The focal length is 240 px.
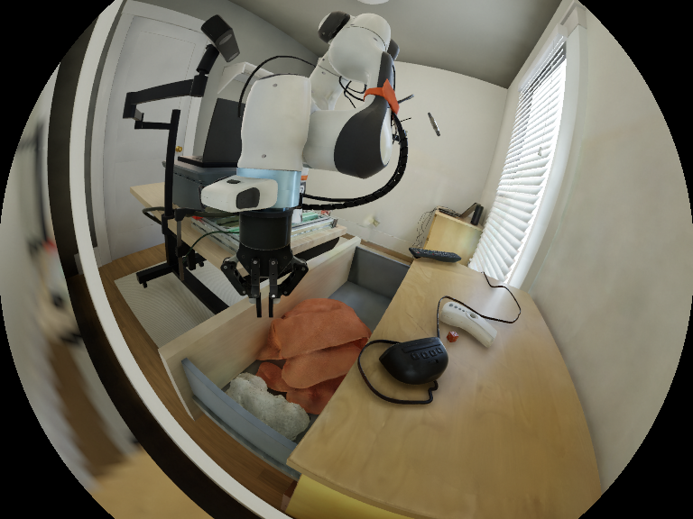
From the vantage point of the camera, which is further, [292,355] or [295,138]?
[292,355]

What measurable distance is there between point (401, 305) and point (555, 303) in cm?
56.0

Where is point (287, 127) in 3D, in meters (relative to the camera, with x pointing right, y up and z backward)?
(-0.068, 0.152, -0.241)

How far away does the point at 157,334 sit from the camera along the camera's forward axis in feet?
3.259

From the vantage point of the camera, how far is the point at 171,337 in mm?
1022

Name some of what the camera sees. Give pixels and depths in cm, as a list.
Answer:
- white remote (468, 322): 41.4 cm
- black tv remote (441, 257): 75.9 cm
- black cord (427, 401): 26.3 cm

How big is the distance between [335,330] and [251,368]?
0.736 feet

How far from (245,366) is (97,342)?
117.4cm

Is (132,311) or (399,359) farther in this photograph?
(132,311)

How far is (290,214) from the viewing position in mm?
303

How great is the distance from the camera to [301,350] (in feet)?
1.497

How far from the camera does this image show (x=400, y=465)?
0.593ft

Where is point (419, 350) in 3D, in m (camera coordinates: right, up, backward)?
(0.099, -0.124, -0.301)

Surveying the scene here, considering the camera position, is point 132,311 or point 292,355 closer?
point 292,355

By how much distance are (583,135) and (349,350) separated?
1096 mm

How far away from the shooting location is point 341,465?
17.4cm

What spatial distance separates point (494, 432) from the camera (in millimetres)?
221

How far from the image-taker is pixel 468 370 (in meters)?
0.331
